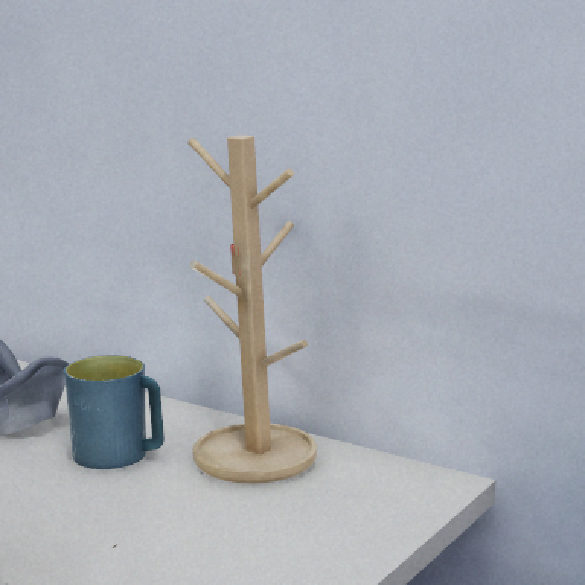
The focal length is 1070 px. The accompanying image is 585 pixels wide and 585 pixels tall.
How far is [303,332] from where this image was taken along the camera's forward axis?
1.137 meters

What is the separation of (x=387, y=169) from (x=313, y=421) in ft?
0.963

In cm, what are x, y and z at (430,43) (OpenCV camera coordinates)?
(12.7, -22.8, 98.3)

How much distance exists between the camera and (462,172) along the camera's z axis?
993 millimetres

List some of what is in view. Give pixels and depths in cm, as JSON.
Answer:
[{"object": "wooden mug tree", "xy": [273, 459], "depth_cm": 107.4}, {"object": "dark teal mug", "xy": [110, 424], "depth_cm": 106.2}, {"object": "gray curved cushion", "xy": [20, 396], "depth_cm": 113.5}]

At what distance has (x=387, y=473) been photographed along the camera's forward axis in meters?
1.062

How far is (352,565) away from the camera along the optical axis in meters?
0.886

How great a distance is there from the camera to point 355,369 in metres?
1.110

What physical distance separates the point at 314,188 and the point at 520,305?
245 millimetres

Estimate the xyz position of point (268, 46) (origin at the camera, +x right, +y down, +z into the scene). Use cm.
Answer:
(-2.3, -24.7, 108.3)

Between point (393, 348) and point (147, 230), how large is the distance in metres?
0.335

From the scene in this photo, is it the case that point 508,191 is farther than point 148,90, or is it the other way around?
point 148,90

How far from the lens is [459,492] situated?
3.339ft

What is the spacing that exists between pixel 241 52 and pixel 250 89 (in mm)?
38

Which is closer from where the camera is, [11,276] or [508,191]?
[508,191]

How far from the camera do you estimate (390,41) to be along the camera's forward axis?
1.005 metres

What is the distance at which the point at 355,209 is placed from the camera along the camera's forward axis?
1.067 m
